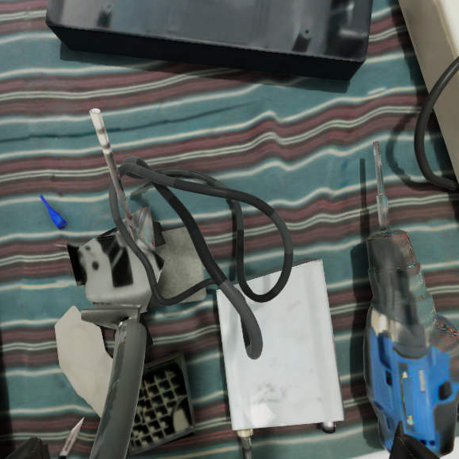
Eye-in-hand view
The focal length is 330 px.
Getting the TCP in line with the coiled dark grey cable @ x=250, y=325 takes 0.4 inches to the right and 0.2 inches up.
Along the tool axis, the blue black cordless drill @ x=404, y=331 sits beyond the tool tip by 4.8 inches.
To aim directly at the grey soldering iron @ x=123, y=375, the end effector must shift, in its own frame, down.
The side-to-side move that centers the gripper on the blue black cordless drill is 4.7 inches to the right.
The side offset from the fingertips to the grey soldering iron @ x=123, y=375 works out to 2.1 inches to the left.
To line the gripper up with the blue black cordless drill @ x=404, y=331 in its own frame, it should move 4.7 inches to the right and 2.0 inches down.
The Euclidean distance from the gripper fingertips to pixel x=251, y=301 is 5.8 inches.
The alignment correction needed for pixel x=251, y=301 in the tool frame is 0.7 inches to the right and 1.6 inches down.
